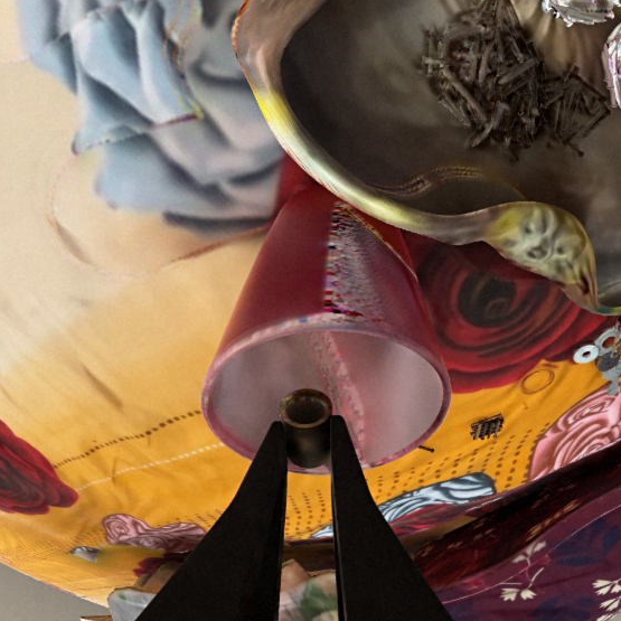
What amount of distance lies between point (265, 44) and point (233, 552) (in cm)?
11.2

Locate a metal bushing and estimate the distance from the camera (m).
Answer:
[307,421], 0.123 m

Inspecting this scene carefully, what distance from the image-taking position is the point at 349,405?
0.162 m

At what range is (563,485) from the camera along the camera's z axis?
39.7 centimetres

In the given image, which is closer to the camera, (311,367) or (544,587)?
(311,367)

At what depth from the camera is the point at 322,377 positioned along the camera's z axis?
174mm

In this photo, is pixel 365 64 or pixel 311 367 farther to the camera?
pixel 311 367

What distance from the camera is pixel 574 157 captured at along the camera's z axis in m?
0.153

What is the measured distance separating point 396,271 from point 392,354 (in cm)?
5.1

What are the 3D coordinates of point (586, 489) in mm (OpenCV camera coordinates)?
(298, 194, 341)

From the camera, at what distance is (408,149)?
0.144m

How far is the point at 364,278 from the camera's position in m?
0.114

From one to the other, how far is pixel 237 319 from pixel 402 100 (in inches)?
4.10

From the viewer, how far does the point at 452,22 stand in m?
0.125

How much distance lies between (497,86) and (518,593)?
1.585ft

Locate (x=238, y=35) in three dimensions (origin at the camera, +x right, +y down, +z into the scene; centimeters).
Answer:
(-1.9, -6.9, 8.6)

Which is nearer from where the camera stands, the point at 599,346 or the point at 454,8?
the point at 454,8

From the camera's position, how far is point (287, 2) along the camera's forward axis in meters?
0.079
